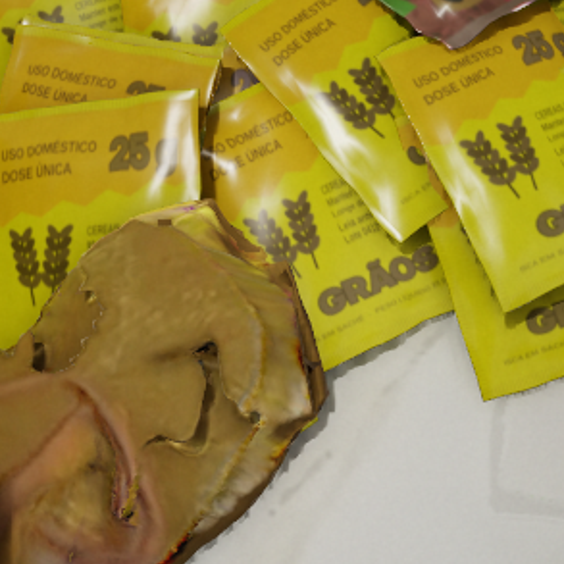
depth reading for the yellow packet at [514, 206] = 35.8 cm.
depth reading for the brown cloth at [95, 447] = 34.3 cm.
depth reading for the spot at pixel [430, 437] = 37.1 cm.
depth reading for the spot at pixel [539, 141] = 36.5 cm.
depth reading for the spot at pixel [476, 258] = 36.9 cm.
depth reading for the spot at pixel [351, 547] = 36.5 cm.
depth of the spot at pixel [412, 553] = 36.3 cm.
